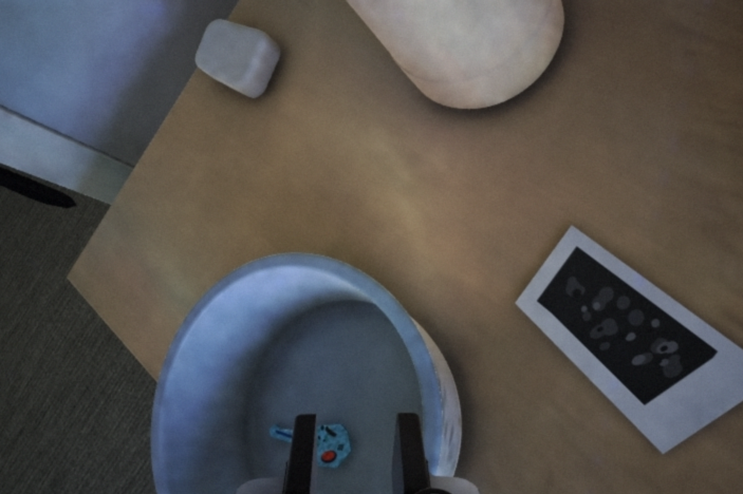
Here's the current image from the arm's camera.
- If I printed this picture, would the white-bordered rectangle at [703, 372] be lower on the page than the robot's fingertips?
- no
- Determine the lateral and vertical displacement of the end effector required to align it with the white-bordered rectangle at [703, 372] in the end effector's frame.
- right: 15.4 cm and down: 2.4 cm
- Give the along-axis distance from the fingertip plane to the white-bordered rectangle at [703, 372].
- about 9.2 cm
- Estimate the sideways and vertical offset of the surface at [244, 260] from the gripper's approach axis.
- left: 7.4 cm and down: 1.8 cm
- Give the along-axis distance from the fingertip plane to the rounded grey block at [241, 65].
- about 28.8 cm
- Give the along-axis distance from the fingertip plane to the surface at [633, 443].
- about 9.0 cm
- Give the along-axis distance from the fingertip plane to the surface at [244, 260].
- about 24.0 cm
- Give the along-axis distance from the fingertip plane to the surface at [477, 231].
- about 17.6 cm
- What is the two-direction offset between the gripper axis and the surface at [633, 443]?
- right: 12.7 cm and down: 6.0 cm
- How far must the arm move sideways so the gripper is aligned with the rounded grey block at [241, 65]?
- left: 7.8 cm
